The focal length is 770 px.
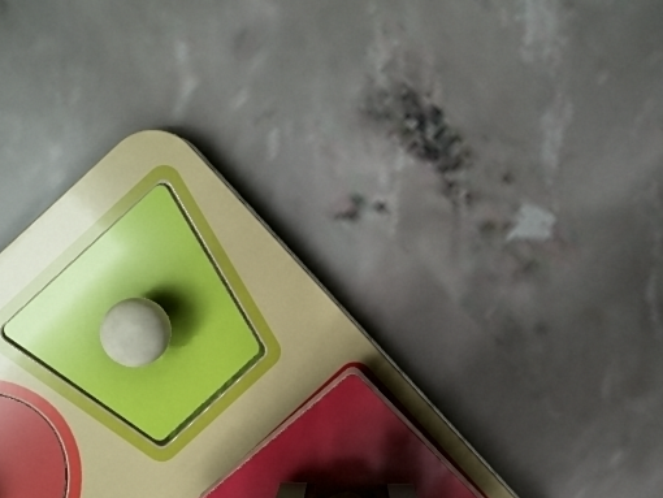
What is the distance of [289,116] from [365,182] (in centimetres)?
2.1

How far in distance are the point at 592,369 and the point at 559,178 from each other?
0.135 feet

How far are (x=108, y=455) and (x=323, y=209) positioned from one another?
66 mm

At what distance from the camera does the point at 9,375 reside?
0.158 m

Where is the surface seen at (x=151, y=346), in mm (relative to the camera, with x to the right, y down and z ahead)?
(-34, 18, 146)

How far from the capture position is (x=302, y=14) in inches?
6.26

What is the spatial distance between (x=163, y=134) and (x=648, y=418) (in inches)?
4.61

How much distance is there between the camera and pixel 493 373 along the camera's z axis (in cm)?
16.3

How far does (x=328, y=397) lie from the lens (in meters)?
0.145

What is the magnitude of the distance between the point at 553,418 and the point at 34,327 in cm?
10.9

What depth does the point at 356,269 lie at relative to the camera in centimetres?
16.2

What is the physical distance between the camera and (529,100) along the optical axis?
0.159 metres

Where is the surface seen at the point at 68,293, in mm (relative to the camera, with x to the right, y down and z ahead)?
(-53, 9, 157)

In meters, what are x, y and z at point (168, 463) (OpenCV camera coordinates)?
(-0.033, 0.043, 0.159)

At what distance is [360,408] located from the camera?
0.146 metres

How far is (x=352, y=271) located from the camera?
16.2 centimetres

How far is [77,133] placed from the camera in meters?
0.161

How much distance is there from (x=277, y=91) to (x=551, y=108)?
0.057m
